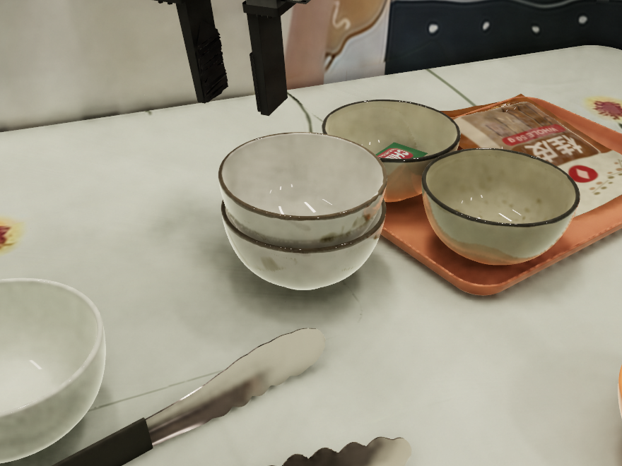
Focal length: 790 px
sensor-to-brown-rimmed white bowl seen at (256, 257) distance (centimeters)	51.9
more distant: the grey green bowl seen at (509, 226) or the point at (174, 133)	point at (174, 133)
the point at (421, 315) z-depth (centimeters)	54.2
depth diff the point at (538, 15) - the point at (396, 164) (centimeters)	35.5
more distant: the point at (94, 370) or the point at (336, 148)	point at (336, 148)
